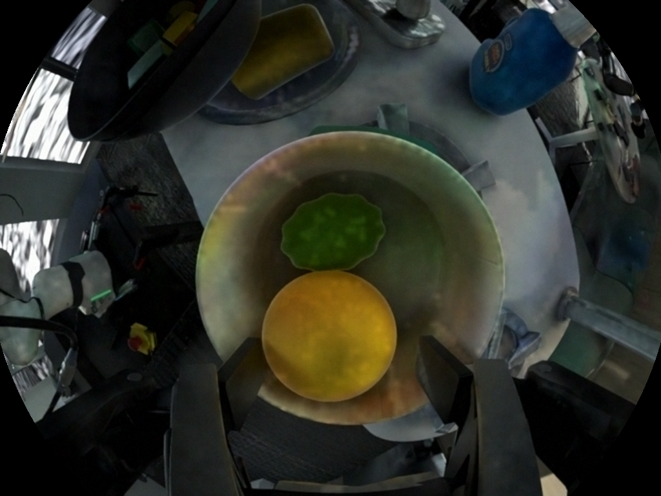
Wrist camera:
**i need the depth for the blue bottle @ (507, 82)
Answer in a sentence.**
The photo places the blue bottle @ (507, 82) at a depth of 99 millimeters.

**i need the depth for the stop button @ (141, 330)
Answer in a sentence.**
The photo places the stop button @ (141, 330) at a depth of 473 millimeters.

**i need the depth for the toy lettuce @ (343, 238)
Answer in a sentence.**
The photo places the toy lettuce @ (343, 238) at a depth of 100 millimeters.

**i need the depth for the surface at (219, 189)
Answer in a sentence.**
The photo places the surface at (219, 189) at a depth of 158 millimeters.

